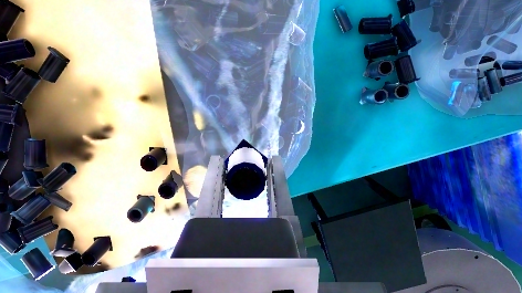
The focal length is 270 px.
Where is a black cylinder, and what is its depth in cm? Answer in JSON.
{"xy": [407, 39], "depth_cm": 32.3}
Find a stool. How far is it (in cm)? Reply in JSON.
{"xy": [365, 247], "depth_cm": 74.7}
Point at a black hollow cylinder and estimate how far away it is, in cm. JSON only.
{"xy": [248, 185], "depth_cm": 13.8}
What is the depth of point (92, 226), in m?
0.337
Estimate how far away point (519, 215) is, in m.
0.659
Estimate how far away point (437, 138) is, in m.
0.365
